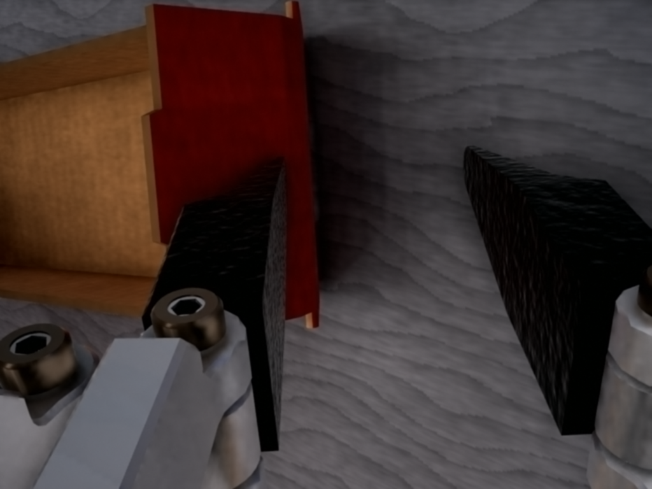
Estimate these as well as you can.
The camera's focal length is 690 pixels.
Question: please estimate depth for the point at (x=437, y=108)
Measure in cm. No need to be exact. Answer in JSON.
Answer: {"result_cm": 15}

Question: how about the point at (x=123, y=391), is it farther than 9.8 cm from the camera
Answer in JSON.
Answer: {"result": false}

Question: camera to the point at (x=549, y=286) distance pls
Measure in cm. No need to be exact. Answer in JSON.
Answer: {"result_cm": 8}

Question: Is the point at (x=569, y=376) nearer the camera than the point at (x=325, y=424) is? Answer in JSON.
Answer: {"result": true}

Question: i need the depth for the point at (x=141, y=314)
Measure in cm. No need to be exact. Answer in JSON.
Answer: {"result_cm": 16}

Question: Tell me the distance from the viewpoint to the point at (x=461, y=258). Measure in cm. No need to be exact. Answer in JSON.
Answer: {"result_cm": 15}

